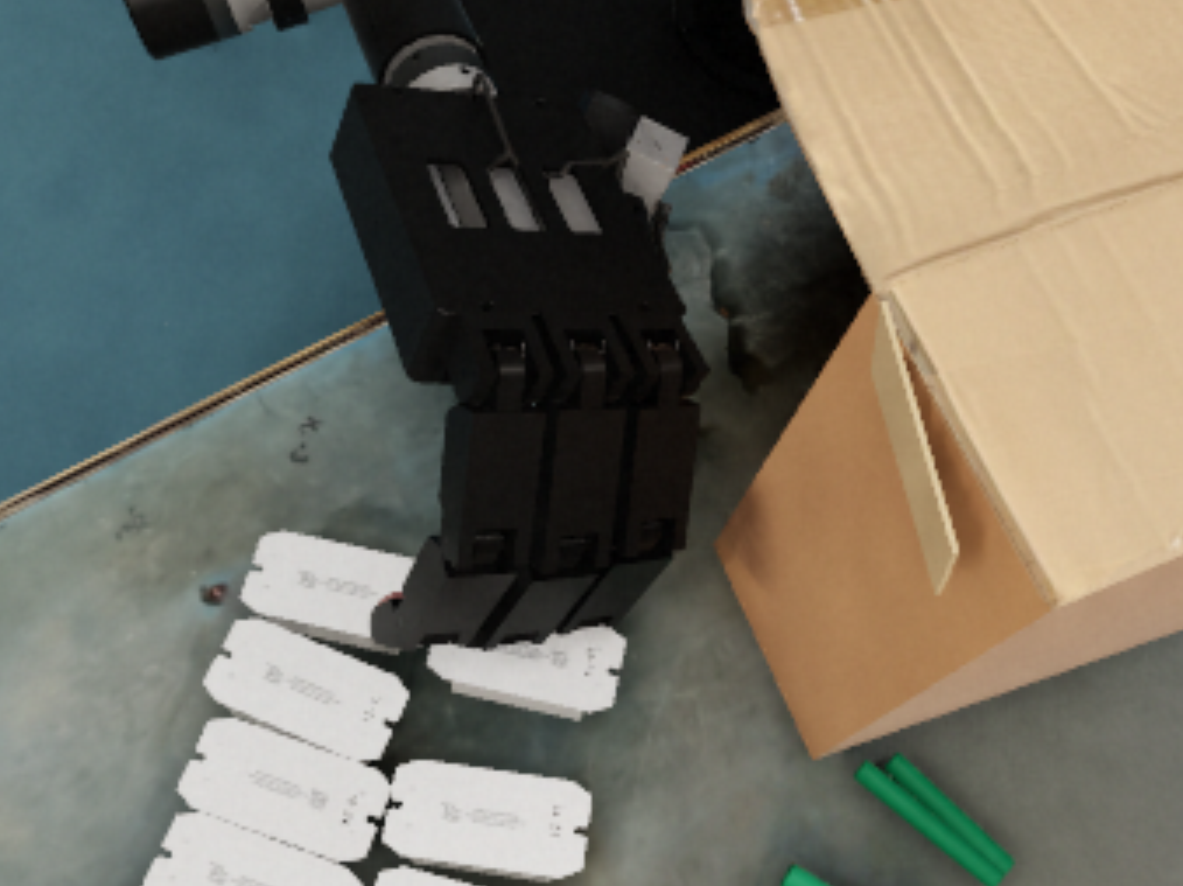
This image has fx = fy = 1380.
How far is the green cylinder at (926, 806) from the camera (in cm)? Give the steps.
Actual size ≈ 7.4 cm
Edges: (869, 759), (1007, 872)
Size in pixels = sqrt((1007 - 869)^2 + (872 - 759)^2) = 178 px
Distance from the camera = focal length * actual size / size in pixels = 1380 * 7.4 / 178 = 57.4 cm
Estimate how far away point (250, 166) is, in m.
1.622
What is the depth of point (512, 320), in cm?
49.2
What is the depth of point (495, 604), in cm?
51.9
